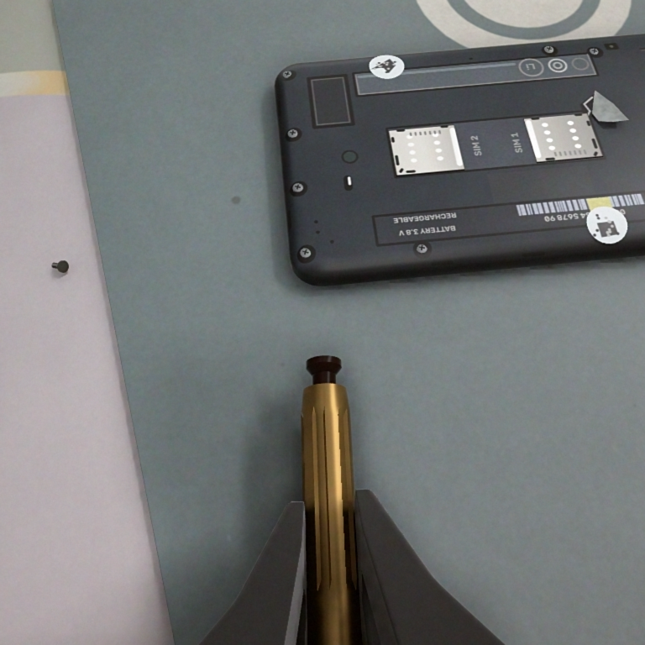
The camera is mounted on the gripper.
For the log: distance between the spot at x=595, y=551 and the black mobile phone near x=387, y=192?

Around 0.10 m.

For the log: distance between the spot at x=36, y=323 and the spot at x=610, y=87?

Around 0.17 m.

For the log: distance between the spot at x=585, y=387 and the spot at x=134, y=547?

Around 0.11 m.

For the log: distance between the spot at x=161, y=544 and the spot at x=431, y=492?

Around 0.06 m.

